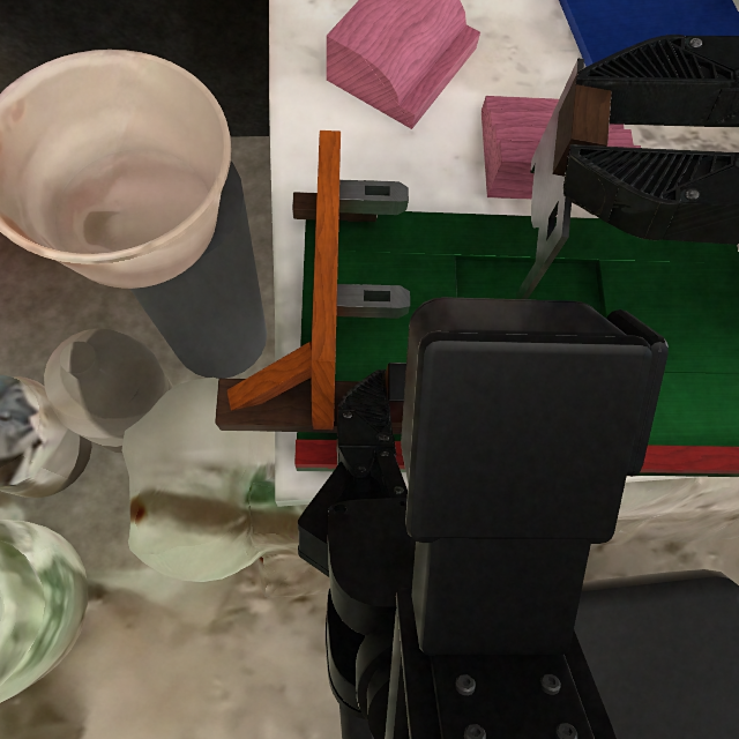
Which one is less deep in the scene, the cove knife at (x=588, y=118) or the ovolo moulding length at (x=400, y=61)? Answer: the cove knife
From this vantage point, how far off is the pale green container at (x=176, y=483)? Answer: 88.8 cm
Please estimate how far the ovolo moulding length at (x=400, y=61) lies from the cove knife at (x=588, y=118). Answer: 20.3 cm
